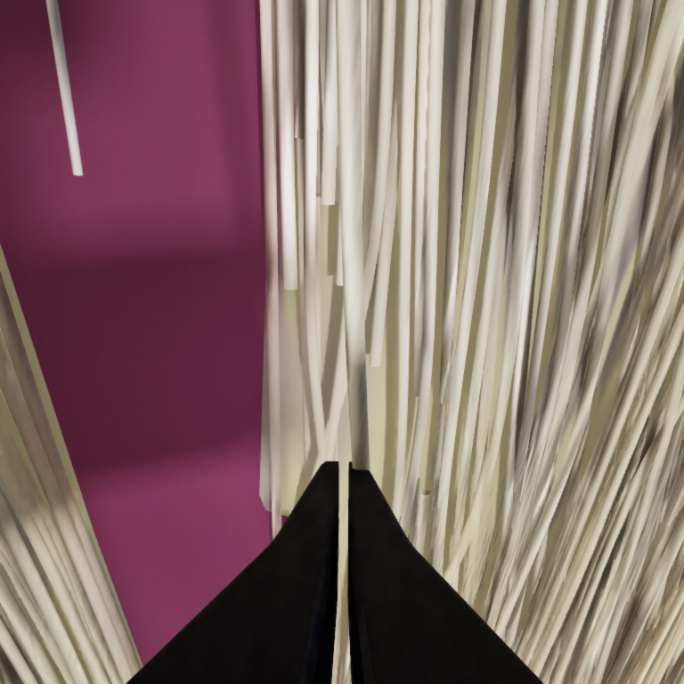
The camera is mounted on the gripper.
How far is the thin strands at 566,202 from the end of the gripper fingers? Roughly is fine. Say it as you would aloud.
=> nine centimetres
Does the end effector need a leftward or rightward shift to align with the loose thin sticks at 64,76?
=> left
